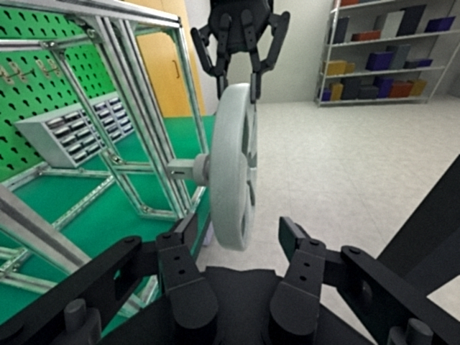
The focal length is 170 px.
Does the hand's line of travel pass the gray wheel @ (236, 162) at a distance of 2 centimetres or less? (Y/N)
N.
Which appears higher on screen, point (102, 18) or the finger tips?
Point (102, 18).
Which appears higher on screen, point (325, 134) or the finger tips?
Point (325, 134).
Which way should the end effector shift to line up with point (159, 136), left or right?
left
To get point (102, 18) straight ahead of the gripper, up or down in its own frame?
up
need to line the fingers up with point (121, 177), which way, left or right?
left
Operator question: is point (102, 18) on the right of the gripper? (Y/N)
N.
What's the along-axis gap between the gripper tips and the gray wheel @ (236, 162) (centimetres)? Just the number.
4.9
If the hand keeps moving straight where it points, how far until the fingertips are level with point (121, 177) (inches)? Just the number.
10.1
